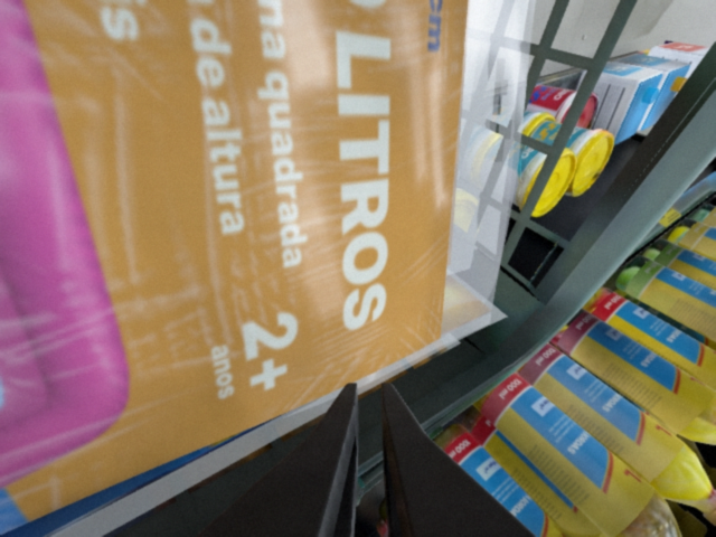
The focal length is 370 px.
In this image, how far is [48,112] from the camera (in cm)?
9.2

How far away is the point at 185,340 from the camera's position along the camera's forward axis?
0.130 meters

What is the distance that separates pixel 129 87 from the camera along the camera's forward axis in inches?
3.91

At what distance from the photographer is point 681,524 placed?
472 millimetres

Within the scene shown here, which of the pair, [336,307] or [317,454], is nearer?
[317,454]

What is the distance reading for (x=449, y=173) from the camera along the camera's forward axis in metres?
0.191

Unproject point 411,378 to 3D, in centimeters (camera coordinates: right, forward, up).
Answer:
(3.3, 23.1, -6.8)

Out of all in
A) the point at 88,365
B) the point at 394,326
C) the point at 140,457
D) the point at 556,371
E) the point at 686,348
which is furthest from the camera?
the point at 686,348

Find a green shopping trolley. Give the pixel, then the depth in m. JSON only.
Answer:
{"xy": [463, 380], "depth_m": 0.235}

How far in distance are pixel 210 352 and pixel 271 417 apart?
0.173 ft

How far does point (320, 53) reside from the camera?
12.6cm

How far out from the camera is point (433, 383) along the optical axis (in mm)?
230

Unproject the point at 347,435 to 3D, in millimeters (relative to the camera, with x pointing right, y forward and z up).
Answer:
(-2, 79, -35)

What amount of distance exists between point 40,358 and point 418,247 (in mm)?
151

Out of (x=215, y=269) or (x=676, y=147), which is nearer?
(x=215, y=269)

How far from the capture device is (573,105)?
0.202 meters

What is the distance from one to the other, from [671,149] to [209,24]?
203mm

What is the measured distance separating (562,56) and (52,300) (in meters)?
0.249
